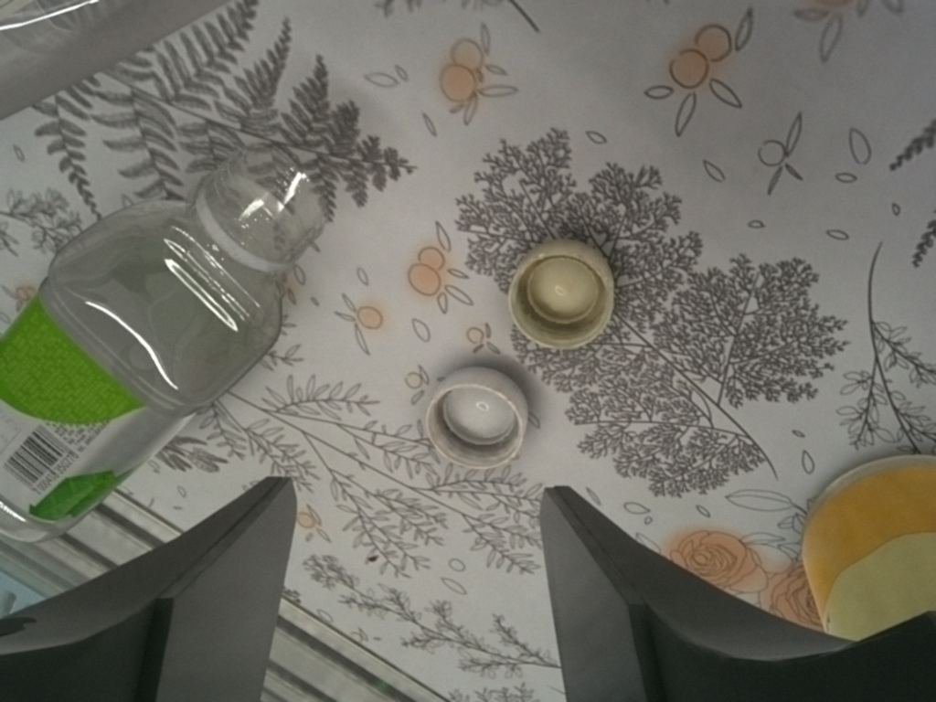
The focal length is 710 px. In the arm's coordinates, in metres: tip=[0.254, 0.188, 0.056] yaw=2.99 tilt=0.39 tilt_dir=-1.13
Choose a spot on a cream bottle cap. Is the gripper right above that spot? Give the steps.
Cream bottle cap: pixel (539, 295)
Going straight down, the gripper lands at: (495, 304)
Offset right in the picture ≈ 0.013 m
Offset up in the picture ≈ 0.005 m
Picture right, in the arm's axes = (cos(yaw), sin(yaw)) = (cos(2.99), sin(2.99)) = (-0.989, 0.151)
Picture up, in the arm's axes = (-sin(yaw), cos(yaw)) = (-0.151, -0.989)
Move = offset right × picture right + offset up × picture up = 0.013 × (-0.989, 0.151) + 0.005 × (-0.151, -0.989) = (-0.014, -0.003) m
Goal = tip + move = (0.254, 0.188) + (-0.014, -0.003) = (0.240, 0.185) m
Distance to move = √((-0.014)² + (-0.003)²) = 0.014 m
Lined up (within 0.02 m)? 0.014 < 0.02, so yes
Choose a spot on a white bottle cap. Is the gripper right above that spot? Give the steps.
White bottle cap: pixel (479, 413)
Going straight down, the gripper lands at: (495, 304)
Offset right in the picture ≈ -0.004 m
Offset up in the picture ≈ -0.040 m
Picture right, in the arm's axes = (cos(yaw), sin(yaw)) = (cos(2.99), sin(2.99)) = (-0.989, 0.151)
Picture up, in the arm's axes = (-sin(yaw), cos(yaw)) = (-0.151, -0.989)
Move = offset right × picture right + offset up × picture up = -0.004 × (-0.989, 0.151) + (-0.040) × (-0.151, -0.989) = (0.010, 0.039) m
Goal = tip + move = (0.254, 0.188) + (0.010, 0.039) = (0.264, 0.227) m
Distance to move = √(0.010² + 0.039²) = 0.040 m
Lined up (within 0.02 m)? 0.040 ≥ 0.02, so no
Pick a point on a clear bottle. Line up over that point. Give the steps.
Clear bottle: pixel (96, 345)
Going straight down, the gripper lands at: (495, 304)
Offset right in the picture ≈ -0.099 m
Offset up in the picture ≈ 0.001 m
Picture right, in the arm's axes = (cos(yaw), sin(yaw)) = (cos(2.99), sin(2.99)) = (-0.989, 0.151)
Picture up, in the arm's axes = (-sin(yaw), cos(yaw)) = (-0.151, -0.989)
Move = offset right × picture right + offset up × picture up = -0.099 × (-0.989, 0.151) + 0.001 × (-0.151, -0.989) = (0.098, -0.016) m
Goal = tip + move = (0.254, 0.188) + (0.098, -0.016) = (0.352, 0.172) m
Distance to move = √(0.098² + (-0.016)²) = 0.099 m
Lined up before the move (within 0.02 m)? 0.099 ≥ 0.02, so no
